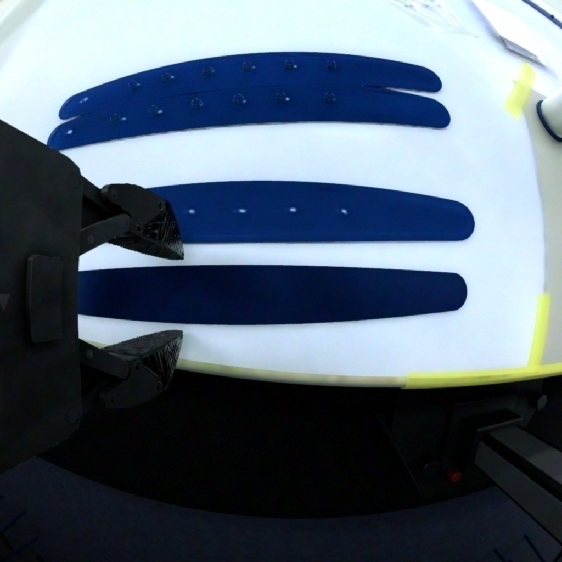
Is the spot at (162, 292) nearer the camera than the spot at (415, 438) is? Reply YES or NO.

YES

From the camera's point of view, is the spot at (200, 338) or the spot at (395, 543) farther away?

The spot at (395, 543)

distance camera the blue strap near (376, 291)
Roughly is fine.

Roughly 0.19 m

